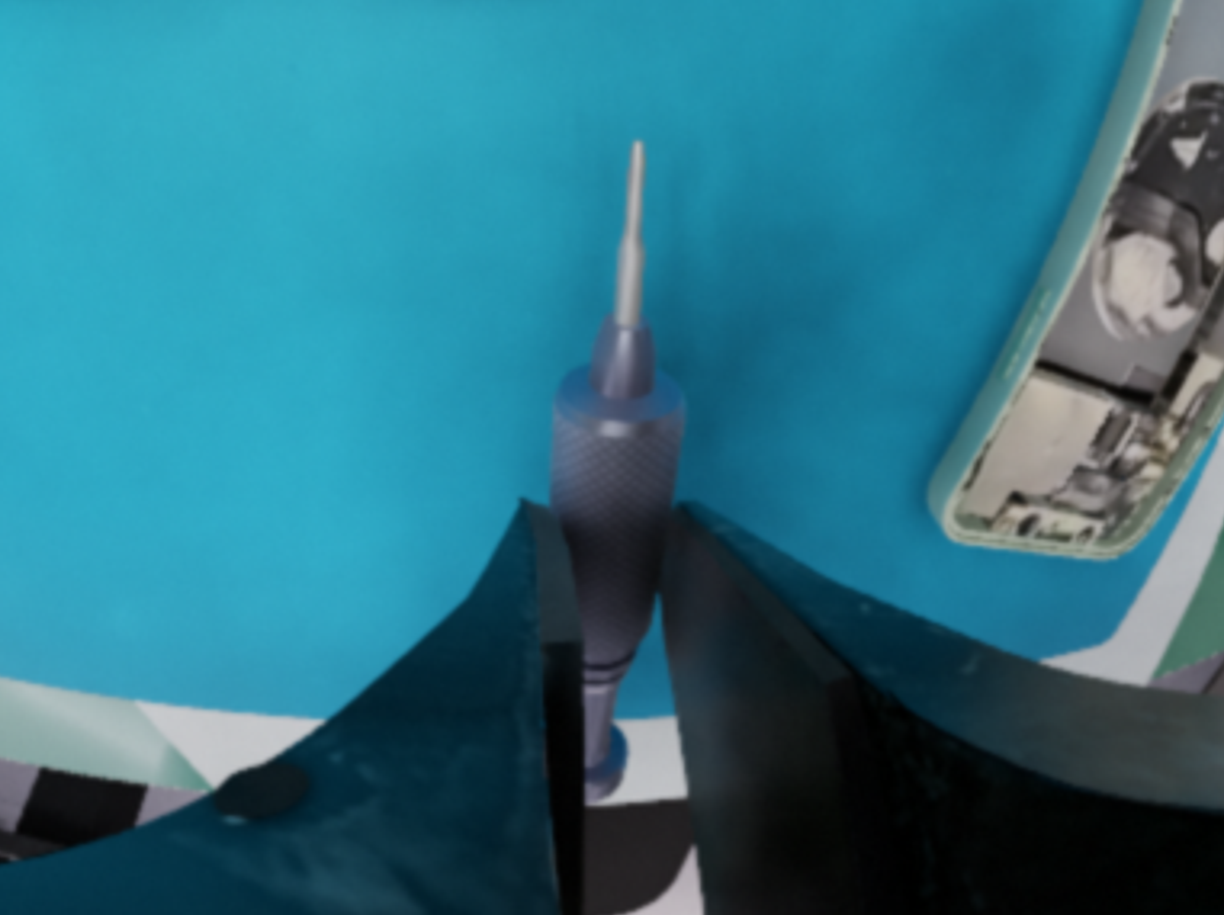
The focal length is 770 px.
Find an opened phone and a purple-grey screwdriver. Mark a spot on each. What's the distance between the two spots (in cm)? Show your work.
Opened phone: pixel (1087, 428), depth ~ 11.8 cm
Purple-grey screwdriver: pixel (605, 451), depth ~ 8.5 cm
Gap in the image plane ~ 10.0 cm
Depth gap = 11.8 - 8.5 = 3.3 cm
Total distance = sqrt(gap in the image plane**2 + depth gap**2) = sqrt(10.0**2 + 3.3**2) = 10.5 cm
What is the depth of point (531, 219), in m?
0.105
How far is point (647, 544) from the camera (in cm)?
9.3
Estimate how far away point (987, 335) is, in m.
0.115
